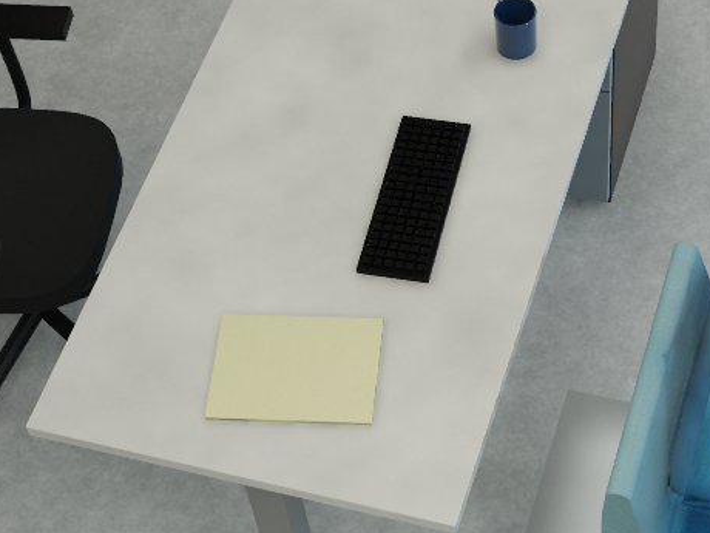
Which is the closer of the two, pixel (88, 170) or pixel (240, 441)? Pixel (240, 441)
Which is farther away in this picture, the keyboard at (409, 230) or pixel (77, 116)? Pixel (77, 116)
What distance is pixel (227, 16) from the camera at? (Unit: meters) 3.59 m
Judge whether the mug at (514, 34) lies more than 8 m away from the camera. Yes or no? No
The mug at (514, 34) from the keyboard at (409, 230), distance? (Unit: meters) 0.46 m
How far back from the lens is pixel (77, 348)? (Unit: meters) 3.15 m
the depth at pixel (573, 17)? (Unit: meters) 3.50 m
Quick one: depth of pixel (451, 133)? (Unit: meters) 3.33 m
